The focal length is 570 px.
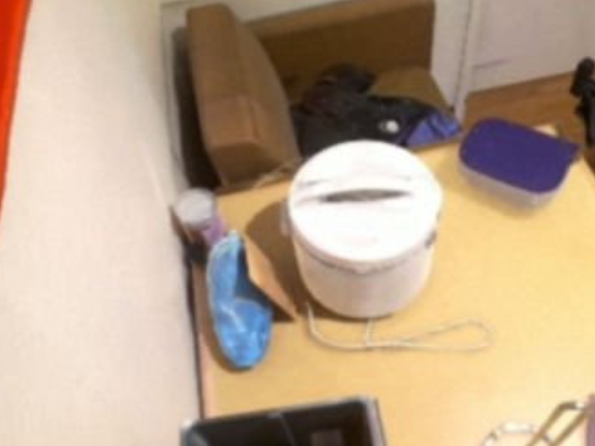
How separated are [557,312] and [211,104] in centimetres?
90.2

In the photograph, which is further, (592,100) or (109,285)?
(592,100)

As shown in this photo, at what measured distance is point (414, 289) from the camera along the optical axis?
1039 millimetres

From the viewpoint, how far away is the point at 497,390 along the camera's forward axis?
988 mm

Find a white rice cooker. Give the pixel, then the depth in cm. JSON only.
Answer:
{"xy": [369, 260], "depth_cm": 89.6}

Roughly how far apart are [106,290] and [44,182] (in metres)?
0.171

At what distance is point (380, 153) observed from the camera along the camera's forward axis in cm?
101.9

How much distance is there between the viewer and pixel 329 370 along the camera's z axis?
104.3cm

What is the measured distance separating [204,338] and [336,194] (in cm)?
39.6

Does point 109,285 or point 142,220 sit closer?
point 109,285

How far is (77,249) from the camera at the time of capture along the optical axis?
25.13 inches

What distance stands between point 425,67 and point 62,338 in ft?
5.714

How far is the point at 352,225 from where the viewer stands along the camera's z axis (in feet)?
3.076

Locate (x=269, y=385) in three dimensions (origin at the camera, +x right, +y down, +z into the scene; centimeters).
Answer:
(-5.3, 30.0, 104.0)

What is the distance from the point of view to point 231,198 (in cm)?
130.6

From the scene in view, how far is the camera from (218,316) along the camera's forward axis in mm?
1038

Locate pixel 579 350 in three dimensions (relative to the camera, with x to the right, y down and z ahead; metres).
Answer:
(0.503, 0.229, 1.012)
